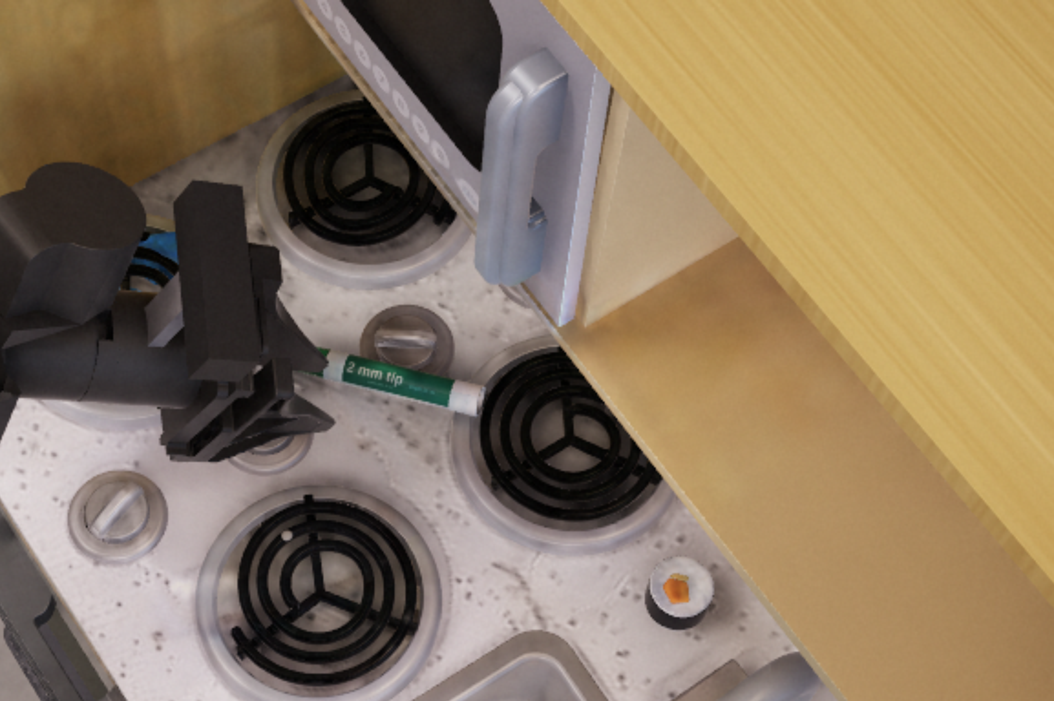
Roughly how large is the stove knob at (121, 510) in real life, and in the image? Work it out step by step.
Real span ~ 3.5 cm
Edge pixels: (85, 518), (149, 505)
Span in pixels = sqrt((149 - 85)**2 + (518 - 505)**2) = 65 px
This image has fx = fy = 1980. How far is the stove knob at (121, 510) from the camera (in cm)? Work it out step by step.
Depth = focal length * real span / span in pixels = 1980 * 3.5 / 65 = 106.6 cm
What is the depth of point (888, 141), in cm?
68.1
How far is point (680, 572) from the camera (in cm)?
105.7
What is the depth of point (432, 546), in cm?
108.8
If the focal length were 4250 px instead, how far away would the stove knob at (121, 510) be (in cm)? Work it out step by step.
Depth = focal length * real span / span in pixels = 4250 * 3.5 / 65 = 228.8 cm
